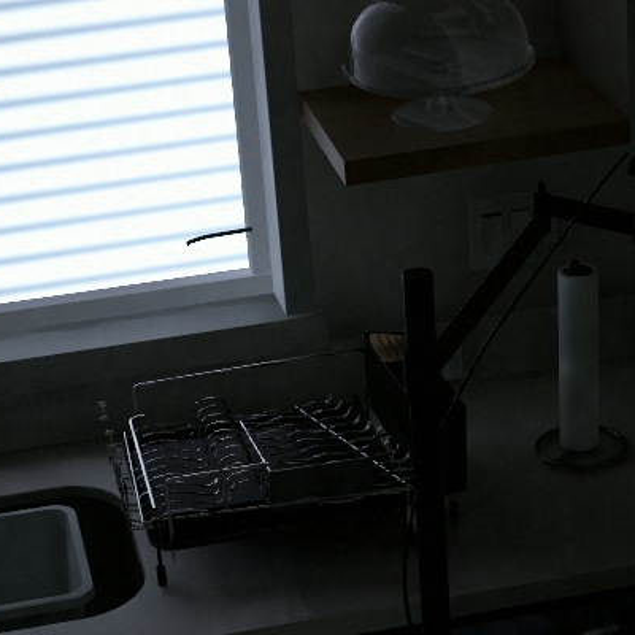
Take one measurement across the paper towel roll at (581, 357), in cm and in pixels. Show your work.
Physical span ≈ 5.8 cm
Opposite edges: (558, 357), (598, 357)
Span in the image = 598 − 558 = 40 px
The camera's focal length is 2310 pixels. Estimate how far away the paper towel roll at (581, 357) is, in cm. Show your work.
Depth = focal length × physical span / span in the image = 2310 × 5.8 / 40 = 334.9 cm
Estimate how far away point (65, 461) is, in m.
3.61
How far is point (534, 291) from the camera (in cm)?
374.4
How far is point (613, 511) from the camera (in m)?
3.34
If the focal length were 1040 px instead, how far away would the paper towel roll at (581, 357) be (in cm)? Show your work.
Depth = focal length × physical span / span in the image = 1040 × 5.8 / 40 = 150.8 cm
